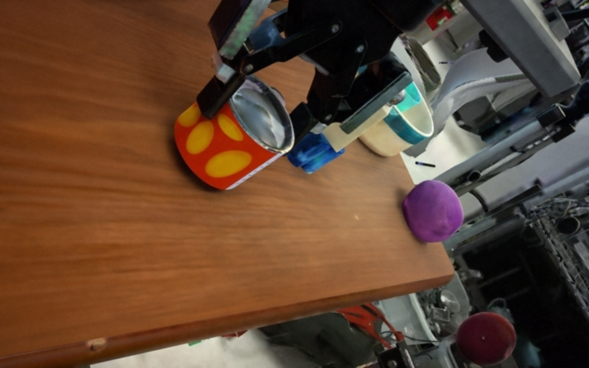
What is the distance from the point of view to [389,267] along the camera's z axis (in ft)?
1.826

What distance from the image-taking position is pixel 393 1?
0.315m

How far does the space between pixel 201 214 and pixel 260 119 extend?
0.077 meters

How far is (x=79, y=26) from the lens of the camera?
1.258 feet

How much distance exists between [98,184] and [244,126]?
0.093m

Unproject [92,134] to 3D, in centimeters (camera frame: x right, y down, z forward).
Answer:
(-12.3, -3.0, 34.5)

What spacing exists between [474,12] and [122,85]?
236mm

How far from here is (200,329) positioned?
0.339 metres

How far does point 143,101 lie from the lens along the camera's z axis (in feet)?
1.299

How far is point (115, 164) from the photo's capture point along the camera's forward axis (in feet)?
1.139

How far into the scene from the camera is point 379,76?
0.389 metres

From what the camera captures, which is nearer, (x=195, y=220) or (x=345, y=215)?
(x=195, y=220)

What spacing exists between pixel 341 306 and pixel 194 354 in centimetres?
92.5

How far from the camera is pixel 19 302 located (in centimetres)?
26.0

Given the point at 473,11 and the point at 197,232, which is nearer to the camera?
the point at 473,11

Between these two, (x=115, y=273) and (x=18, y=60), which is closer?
(x=115, y=273)

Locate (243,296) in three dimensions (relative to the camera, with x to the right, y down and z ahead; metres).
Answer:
(-0.034, 0.075, 0.376)

